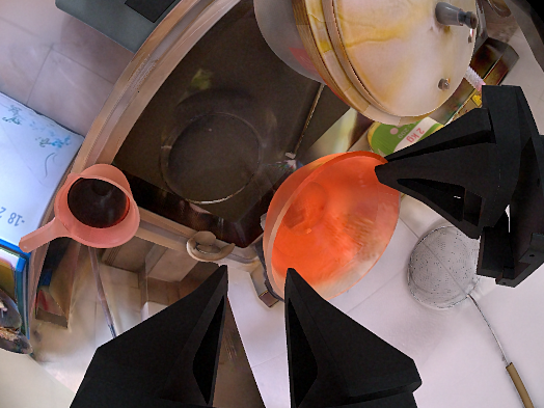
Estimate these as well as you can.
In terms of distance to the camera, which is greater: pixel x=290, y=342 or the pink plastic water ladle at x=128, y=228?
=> pink plastic water ladle at x=128, y=228
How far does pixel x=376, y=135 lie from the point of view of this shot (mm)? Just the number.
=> 511
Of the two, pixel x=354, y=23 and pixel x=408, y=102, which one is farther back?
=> pixel x=408, y=102
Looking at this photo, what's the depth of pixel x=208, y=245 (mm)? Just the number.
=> 563
